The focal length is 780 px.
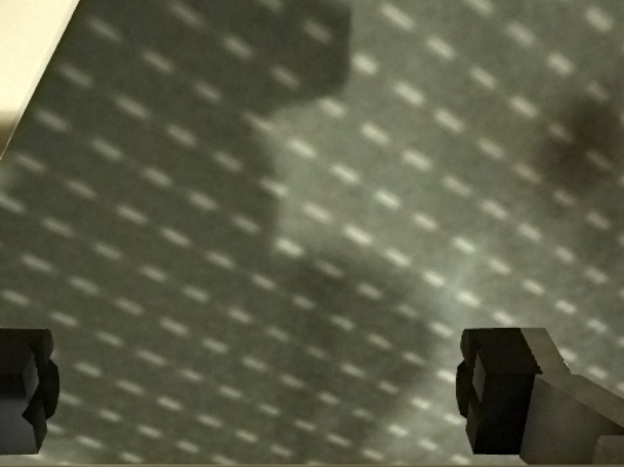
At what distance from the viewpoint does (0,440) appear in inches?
5.22

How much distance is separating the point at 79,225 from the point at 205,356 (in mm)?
108

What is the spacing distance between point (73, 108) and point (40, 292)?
107 mm

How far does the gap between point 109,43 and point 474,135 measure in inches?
7.17

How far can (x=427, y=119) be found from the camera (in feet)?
1.27

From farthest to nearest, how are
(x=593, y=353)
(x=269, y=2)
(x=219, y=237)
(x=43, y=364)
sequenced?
(x=593, y=353)
(x=219, y=237)
(x=269, y=2)
(x=43, y=364)

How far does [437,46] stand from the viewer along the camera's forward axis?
37.1 cm

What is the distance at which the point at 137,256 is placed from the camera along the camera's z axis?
40.5cm

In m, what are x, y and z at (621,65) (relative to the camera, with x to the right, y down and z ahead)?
(0.150, -0.081, 0.388)

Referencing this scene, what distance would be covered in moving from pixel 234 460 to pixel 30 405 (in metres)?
0.37

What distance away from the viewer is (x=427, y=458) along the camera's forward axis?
1.666 ft

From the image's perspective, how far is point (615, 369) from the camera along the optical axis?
489mm

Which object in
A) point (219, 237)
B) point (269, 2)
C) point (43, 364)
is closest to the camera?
point (43, 364)

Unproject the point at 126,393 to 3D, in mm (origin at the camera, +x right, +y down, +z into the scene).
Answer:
(-110, 94, 450)

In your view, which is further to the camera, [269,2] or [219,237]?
[219,237]

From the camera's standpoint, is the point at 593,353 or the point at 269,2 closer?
the point at 269,2

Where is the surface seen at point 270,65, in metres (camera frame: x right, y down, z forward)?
(-0.019, -0.078, 0.364)

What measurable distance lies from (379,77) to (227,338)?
168mm

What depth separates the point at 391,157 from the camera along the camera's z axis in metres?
0.40

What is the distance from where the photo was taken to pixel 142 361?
44.0cm

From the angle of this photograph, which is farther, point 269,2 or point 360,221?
point 360,221

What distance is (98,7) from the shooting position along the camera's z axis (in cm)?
34.1

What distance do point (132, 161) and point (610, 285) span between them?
0.28m
